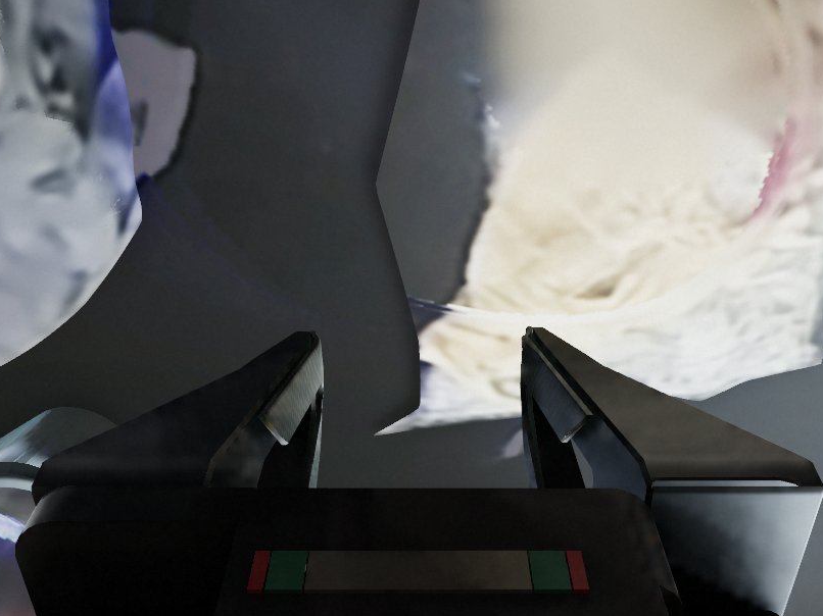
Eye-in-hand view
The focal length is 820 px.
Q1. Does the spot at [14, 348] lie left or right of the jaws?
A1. Left.

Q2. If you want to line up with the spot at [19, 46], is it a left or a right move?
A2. Left.

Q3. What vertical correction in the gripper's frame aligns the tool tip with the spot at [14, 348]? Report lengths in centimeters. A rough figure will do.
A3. Down 5 cm.

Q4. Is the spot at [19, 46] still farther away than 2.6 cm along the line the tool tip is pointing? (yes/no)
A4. Yes.

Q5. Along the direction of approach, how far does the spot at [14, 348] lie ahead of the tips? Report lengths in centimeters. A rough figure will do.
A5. Approximately 8 cm.

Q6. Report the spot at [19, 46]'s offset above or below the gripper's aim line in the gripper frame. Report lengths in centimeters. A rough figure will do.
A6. Up 5 cm.

